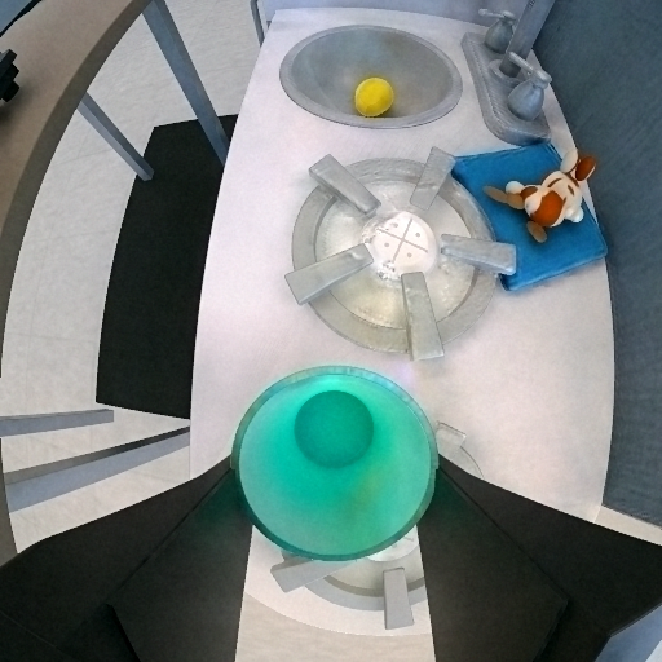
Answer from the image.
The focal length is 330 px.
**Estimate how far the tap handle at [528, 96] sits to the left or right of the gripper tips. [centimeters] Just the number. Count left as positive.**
-14.8

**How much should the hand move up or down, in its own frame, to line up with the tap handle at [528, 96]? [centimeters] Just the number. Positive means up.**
21.8

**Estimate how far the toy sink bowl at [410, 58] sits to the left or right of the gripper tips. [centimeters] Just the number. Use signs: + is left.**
-7.9

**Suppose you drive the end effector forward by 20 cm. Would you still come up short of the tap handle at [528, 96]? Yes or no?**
no

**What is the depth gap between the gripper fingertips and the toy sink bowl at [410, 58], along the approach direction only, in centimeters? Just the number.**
15.7

